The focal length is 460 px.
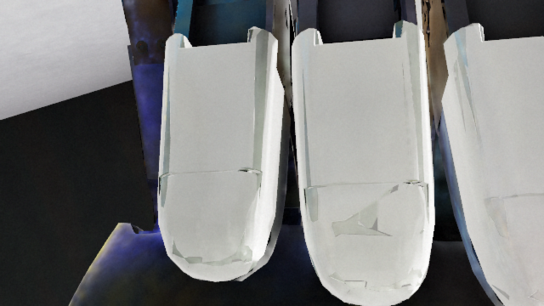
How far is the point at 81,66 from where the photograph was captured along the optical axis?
448 millimetres

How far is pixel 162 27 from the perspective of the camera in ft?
0.33

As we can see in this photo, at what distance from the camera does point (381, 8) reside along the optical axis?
65mm

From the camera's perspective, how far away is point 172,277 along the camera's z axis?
84mm

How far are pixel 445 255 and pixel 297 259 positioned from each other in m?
0.03

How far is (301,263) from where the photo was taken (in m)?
0.08

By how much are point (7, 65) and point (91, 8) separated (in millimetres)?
116

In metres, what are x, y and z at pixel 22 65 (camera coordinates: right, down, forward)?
(-0.203, -0.071, 0.371)

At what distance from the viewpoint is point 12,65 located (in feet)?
1.19

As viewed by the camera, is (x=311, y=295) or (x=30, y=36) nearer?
(x=311, y=295)

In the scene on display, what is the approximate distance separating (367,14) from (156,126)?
59 mm

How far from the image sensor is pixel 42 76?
0.43 metres

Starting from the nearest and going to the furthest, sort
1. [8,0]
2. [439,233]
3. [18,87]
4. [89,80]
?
[439,233] → [8,0] → [18,87] → [89,80]

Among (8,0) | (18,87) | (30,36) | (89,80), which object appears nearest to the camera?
(8,0)

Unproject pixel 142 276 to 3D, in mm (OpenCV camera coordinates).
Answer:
(-24, 23, 86)

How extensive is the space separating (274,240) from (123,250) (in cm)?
4.6

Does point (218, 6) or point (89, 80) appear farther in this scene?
point (89, 80)

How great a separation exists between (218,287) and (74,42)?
0.33 metres

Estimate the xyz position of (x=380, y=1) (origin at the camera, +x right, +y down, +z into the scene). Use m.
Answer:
(0.015, -0.022, 0.065)

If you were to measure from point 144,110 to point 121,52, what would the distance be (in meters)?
0.37

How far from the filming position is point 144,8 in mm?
100

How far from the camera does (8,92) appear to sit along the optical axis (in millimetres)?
453

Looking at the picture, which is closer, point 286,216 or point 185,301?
point 185,301
